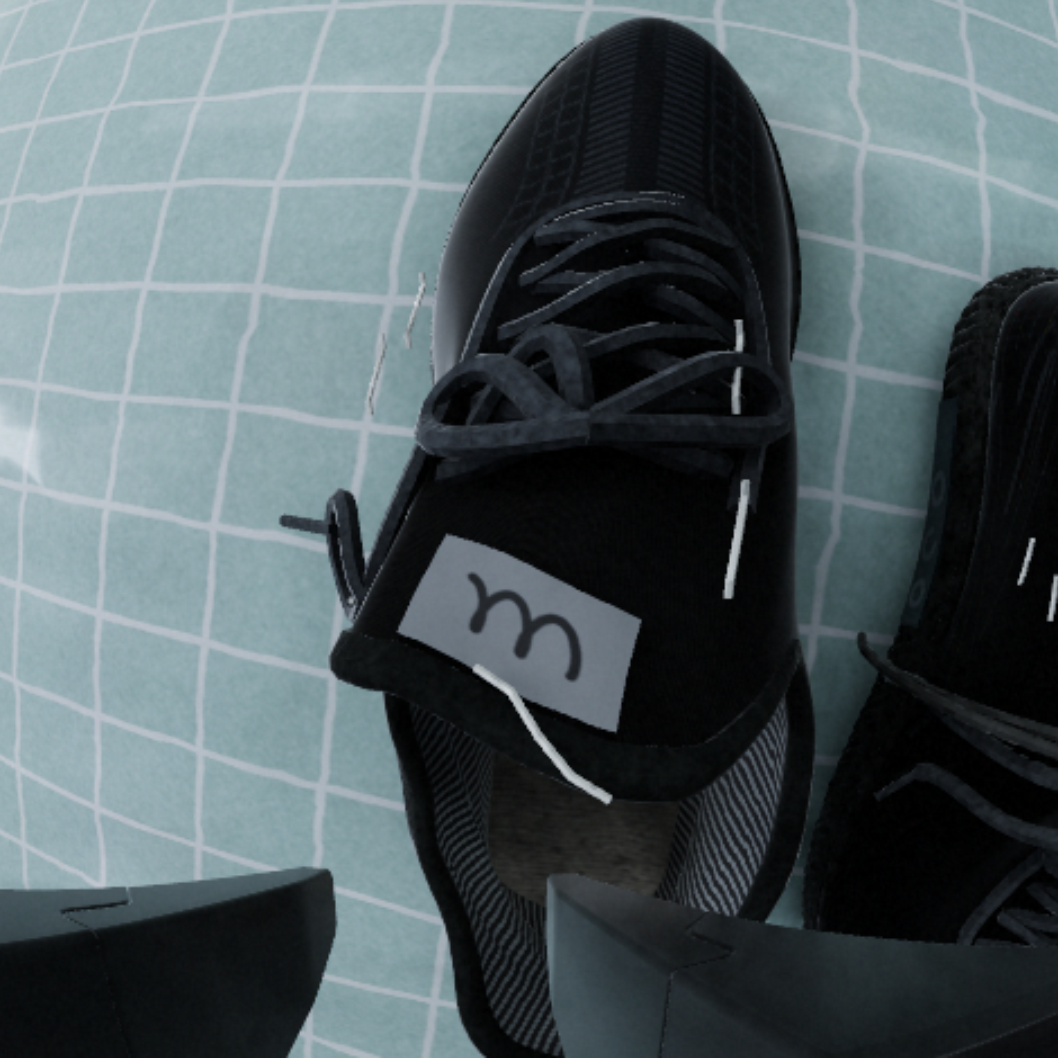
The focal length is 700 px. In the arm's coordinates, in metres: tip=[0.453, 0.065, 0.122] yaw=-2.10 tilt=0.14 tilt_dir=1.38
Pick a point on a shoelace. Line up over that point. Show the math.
Shoelace: pixel (1047, 737)
Where the gripper would land: (516, 715)
Error right in the image ≈ 0.112 m
Error up in the image ≈ 0.010 m (measured parallel to the ground, though from here the point appears below the landing spot)
Image right, in the arm's axes = (cos(yaw), sin(yaw)) = (cos(-2.10), sin(-2.10)) = (-0.505, -0.863)
Image up, in the arm's axes = (-sin(yaw), cos(yaw)) = (0.863, -0.505)
Move = error right · image right + error up · image up = 0.112 · (-0.505, -0.863) + 0.010 · (0.863, -0.505) = (-0.048, -0.102) m
Target = tip + move = (0.453, 0.065) + (-0.048, -0.102) = (0.405, -0.037) m
Distance to move = √((-0.048)² + (-0.102)²) = 0.113 m
Lined up to begin with (within 0.02 m)? 0.113 ≥ 0.02, so no
